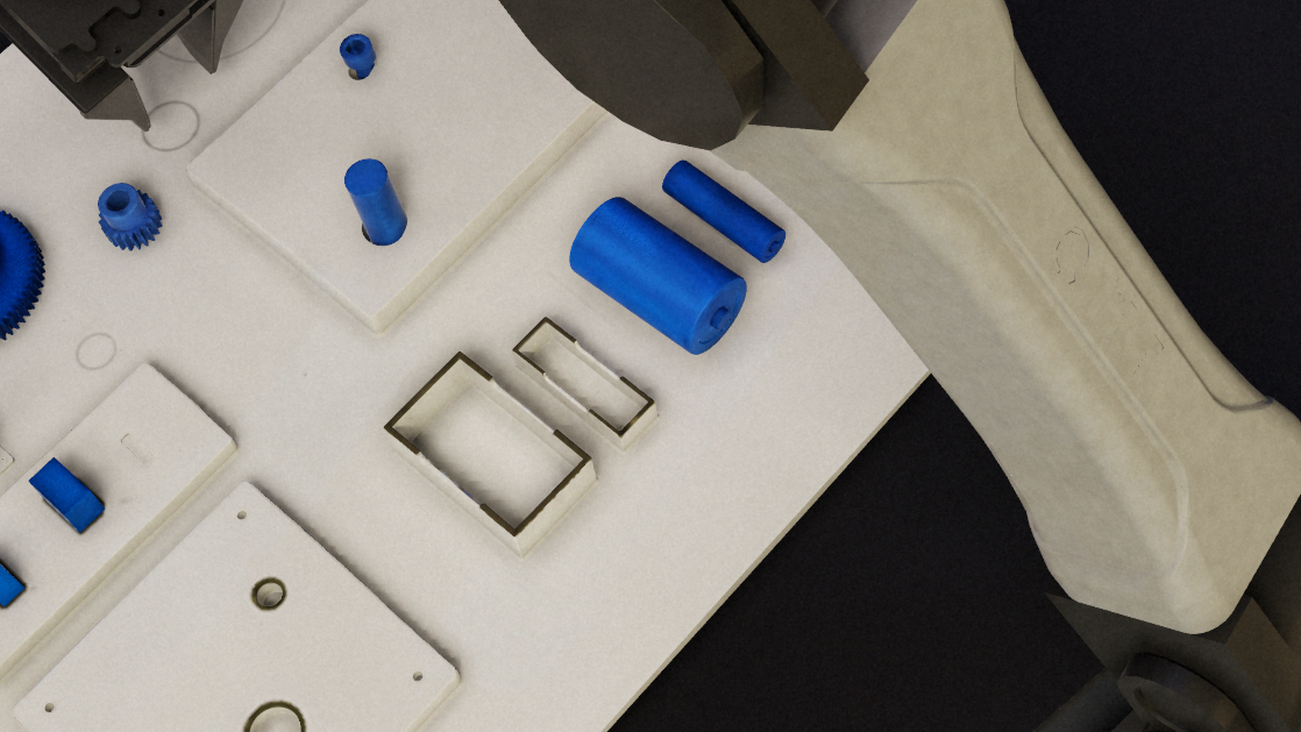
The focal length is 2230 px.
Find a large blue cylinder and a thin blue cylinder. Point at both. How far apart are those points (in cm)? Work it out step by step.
Large blue cylinder: pixel (628, 274), depth ≈ 79.6 cm
Thin blue cylinder: pixel (737, 224), depth ≈ 81.9 cm
Difference in the image plane ≈ 4.3 cm
Depth difference = 81.9 - 79.6 = 2.3 cm
Distance = √(difference in the image plane² + depth difference²) = √(4.3² + 2.3²) = 4.9 cm
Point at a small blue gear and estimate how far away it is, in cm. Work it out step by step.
Location: (118, 212)
Edges: (108, 186), (147, 245)
Apparent size = √((147 - 108)² + (245 - 186)²) = 71 px
Real size ≈ 2.7 cm
Distance from the camera = focal length × real size / apparent size = 2230 × 2.7 / 71 = 84.8 cm
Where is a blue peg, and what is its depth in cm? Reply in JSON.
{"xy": [384, 213], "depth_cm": 81.5}
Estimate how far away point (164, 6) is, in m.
0.78
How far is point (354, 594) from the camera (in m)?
0.77
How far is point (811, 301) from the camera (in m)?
0.81
